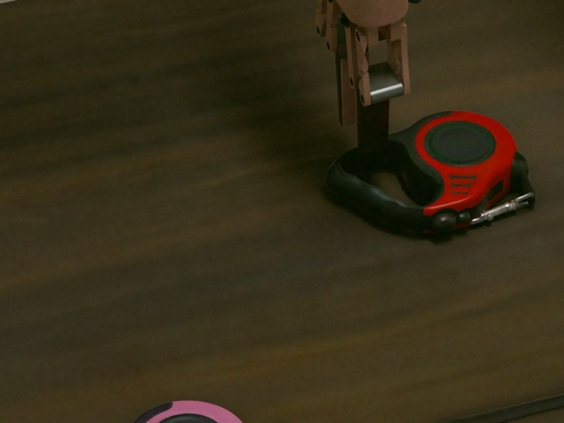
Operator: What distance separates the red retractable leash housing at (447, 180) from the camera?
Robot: 1.69 metres.
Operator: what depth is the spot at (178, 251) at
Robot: 1.68 metres.
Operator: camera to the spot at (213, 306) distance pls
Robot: 1.64 metres.
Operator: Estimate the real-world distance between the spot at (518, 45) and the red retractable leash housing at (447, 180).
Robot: 0.19 metres.
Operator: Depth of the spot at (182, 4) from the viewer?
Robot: 1.88 metres.
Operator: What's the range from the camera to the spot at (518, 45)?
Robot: 1.84 metres.
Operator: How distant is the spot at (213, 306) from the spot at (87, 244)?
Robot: 0.10 metres.
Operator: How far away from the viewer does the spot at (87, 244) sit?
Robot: 1.69 metres.
